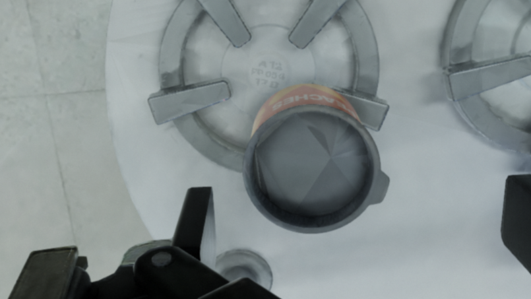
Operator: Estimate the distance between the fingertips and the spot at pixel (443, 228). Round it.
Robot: roughly 21 cm
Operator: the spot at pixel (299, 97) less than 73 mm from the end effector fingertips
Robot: no
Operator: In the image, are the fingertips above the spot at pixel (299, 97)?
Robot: no
